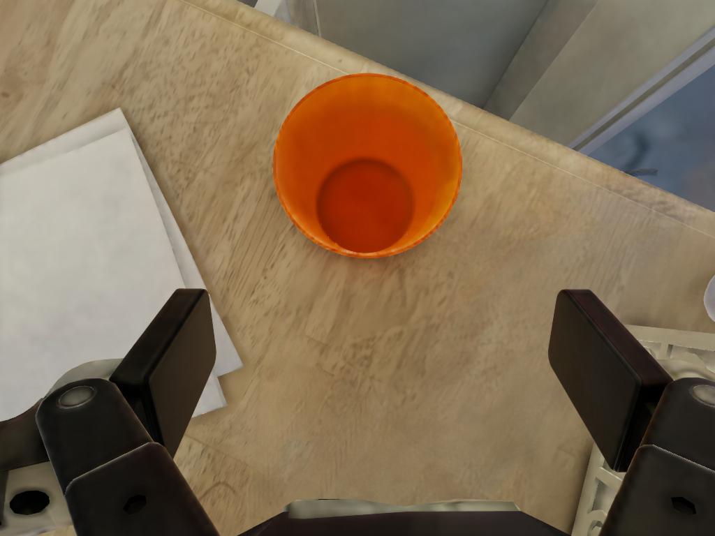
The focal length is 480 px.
Seen from the camera, which is farther off, the spot at <105, 527> or the spot at <211, 380>?
1. the spot at <211, 380> 2. the spot at <105, 527>

1.

Tell me the distance between the orange cup at pixel <338, 169> and the spot at <706, 361>.
1. 94 millimetres 2. 200 millimetres 3. 896 millimetres 4. 423 millimetres

2.

Depth reading at the spot at <98, 340>?
1. 183 millimetres 2. 401 millimetres 3. 271 millimetres 4. 593 millimetres

3.

